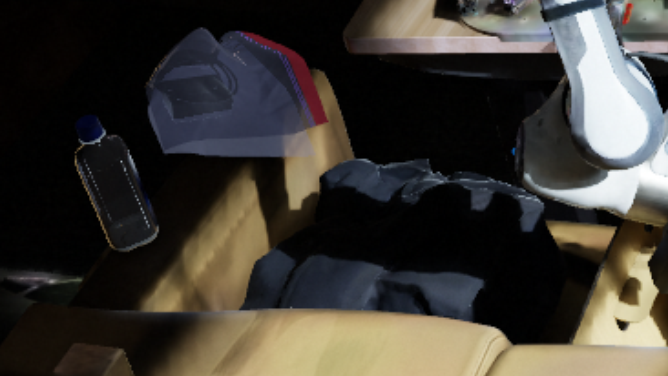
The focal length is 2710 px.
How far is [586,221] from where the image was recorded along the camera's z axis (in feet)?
11.818

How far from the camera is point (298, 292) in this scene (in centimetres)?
329.6

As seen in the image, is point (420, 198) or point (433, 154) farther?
point (433, 154)

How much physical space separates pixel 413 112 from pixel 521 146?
1.704m

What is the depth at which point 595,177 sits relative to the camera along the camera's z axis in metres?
2.932

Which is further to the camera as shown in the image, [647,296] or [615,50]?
[647,296]

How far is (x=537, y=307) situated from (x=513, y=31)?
354mm

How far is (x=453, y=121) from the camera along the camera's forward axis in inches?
180.59

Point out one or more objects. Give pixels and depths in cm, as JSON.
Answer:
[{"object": "sofa back cushion", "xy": [232, 356], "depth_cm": 281.8}, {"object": "bottle", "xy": [128, 210], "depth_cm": 325.8}, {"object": "clear plastic packaging", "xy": [198, 88], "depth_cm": 337.3}]

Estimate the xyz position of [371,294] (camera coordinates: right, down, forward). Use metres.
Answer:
(0.045, 0.129, 3.285)

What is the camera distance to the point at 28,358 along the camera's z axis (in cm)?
293.0

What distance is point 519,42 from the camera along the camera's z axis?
3362 mm

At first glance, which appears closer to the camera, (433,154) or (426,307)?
(426,307)

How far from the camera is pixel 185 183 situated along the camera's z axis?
3.388m

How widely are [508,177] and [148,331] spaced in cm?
160.2

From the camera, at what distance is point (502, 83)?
3.477 metres

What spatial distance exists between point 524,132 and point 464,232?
35.1 centimetres

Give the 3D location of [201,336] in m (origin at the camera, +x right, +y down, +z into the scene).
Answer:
(-0.140, 0.157, 2.860)
